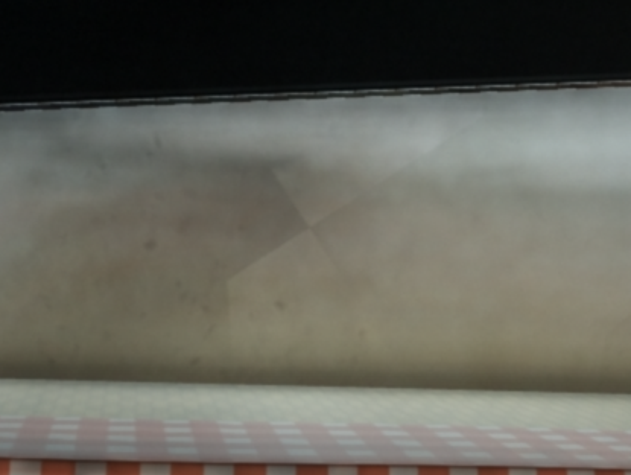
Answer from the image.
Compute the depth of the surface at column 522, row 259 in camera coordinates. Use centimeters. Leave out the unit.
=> 33.3
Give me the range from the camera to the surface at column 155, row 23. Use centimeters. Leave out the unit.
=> 28.7
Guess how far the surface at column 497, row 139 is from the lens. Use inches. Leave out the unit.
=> 12.8
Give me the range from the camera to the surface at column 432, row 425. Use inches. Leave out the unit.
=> 11.0
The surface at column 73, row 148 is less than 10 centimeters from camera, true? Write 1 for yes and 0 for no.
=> 0
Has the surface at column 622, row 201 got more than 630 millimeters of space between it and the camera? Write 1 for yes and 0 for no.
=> 0
